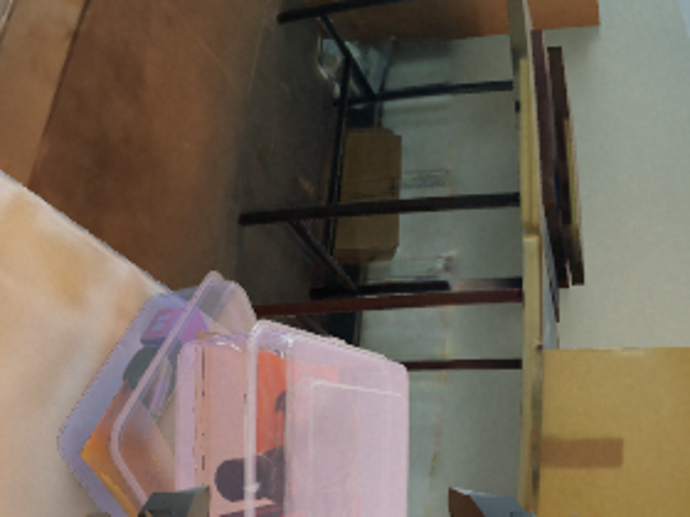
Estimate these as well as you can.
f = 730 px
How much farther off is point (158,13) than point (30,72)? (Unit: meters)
0.39 m
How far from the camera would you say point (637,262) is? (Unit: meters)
1.96 m
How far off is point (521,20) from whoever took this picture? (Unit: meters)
1.70 m
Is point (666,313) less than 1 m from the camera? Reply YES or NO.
NO
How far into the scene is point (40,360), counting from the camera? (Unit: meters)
0.26 m
